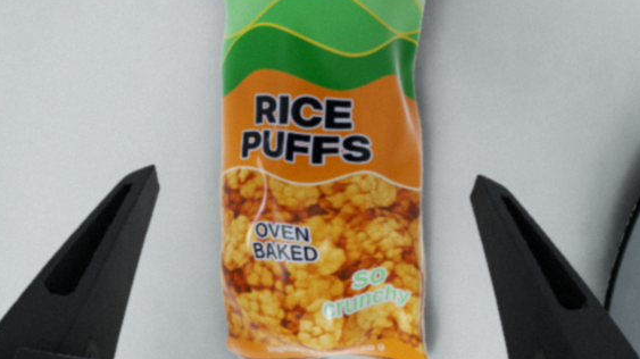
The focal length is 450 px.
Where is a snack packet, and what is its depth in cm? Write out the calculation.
Location: (284, 170)
Endpoints: (222, 148), (421, 152)
Size in the image = sqrt((421 - 222)**2 + (152 - 148)**2) = 199 px
Real size ~ 7.9 cm
Depth = focal length * real size / size in the image = 450 * 7.9 / 199 = 17.9 cm
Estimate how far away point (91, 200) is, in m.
0.23
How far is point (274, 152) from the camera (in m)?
0.16
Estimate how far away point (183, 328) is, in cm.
23.0
